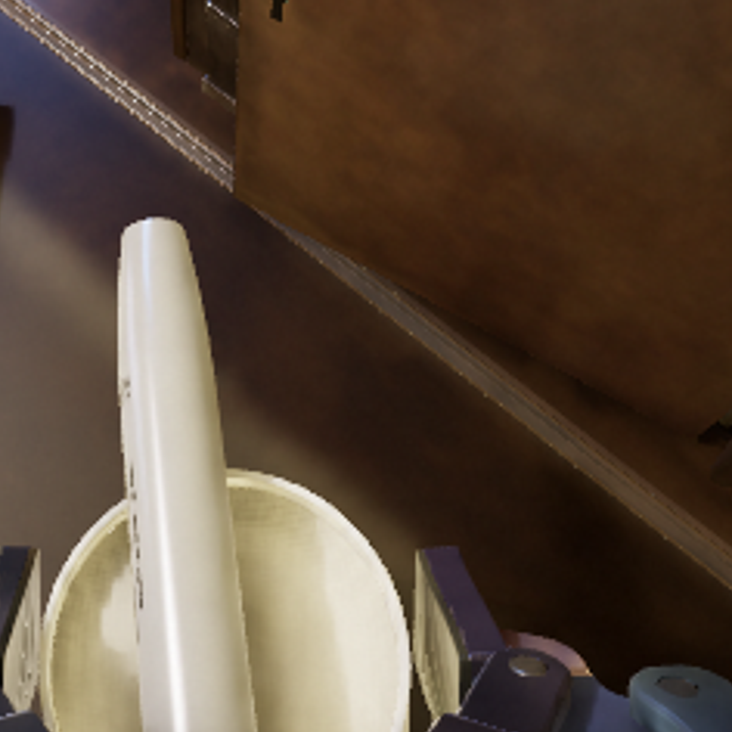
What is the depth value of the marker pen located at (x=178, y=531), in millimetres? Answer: 177
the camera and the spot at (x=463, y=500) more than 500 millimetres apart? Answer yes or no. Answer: No.
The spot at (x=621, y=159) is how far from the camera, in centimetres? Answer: 24.6
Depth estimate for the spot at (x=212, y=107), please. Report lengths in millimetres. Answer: 366
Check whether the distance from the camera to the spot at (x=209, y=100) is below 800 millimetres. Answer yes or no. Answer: Yes.
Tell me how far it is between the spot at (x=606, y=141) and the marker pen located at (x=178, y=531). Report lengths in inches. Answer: 4.9
